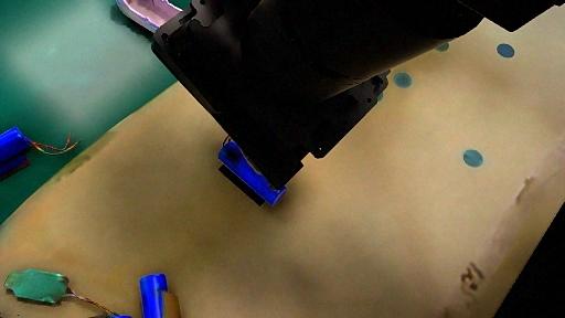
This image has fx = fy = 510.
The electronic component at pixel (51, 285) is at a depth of 35.2 centimetres.
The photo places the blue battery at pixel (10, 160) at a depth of 40.8 centimetres.
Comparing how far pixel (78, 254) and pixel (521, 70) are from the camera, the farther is pixel (521, 70).
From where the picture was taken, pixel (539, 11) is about 12.8 centimetres away.
